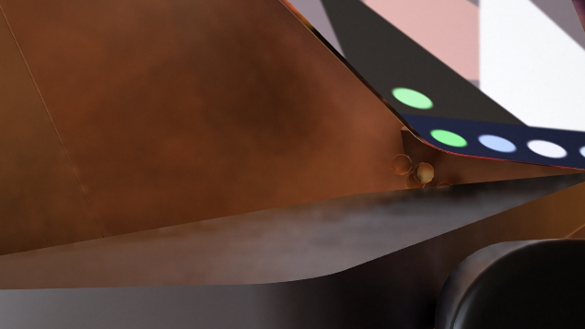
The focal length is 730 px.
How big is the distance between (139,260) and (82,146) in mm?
79

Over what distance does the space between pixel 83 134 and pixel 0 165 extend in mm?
19

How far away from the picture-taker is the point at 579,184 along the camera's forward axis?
14.1 cm

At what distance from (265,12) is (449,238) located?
140 mm

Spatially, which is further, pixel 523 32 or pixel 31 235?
pixel 523 32

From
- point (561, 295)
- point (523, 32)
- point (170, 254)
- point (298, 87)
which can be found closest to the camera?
point (561, 295)

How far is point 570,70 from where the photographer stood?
18.6 centimetres

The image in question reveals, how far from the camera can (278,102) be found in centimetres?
21.5

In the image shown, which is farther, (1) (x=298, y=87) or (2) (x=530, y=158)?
(2) (x=530, y=158)

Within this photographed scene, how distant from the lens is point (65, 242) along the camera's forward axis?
0.16 metres

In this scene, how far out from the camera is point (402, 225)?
89 mm

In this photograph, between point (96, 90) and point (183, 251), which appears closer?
point (183, 251)

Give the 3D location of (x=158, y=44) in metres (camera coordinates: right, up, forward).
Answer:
(-0.031, 0.028, 0.170)

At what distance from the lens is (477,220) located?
0.08 m

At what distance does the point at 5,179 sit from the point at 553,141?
0.17 m

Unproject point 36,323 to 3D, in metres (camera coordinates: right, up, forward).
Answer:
(-0.023, -0.014, 0.065)

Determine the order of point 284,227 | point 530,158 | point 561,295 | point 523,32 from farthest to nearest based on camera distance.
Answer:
1. point 530,158
2. point 523,32
3. point 284,227
4. point 561,295

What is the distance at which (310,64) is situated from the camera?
22.7 cm

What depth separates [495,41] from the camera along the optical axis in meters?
0.18

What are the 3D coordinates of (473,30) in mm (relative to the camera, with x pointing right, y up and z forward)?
(45, 33, 181)

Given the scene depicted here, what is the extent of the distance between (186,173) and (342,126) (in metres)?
0.08

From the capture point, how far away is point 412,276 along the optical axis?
0.07 metres
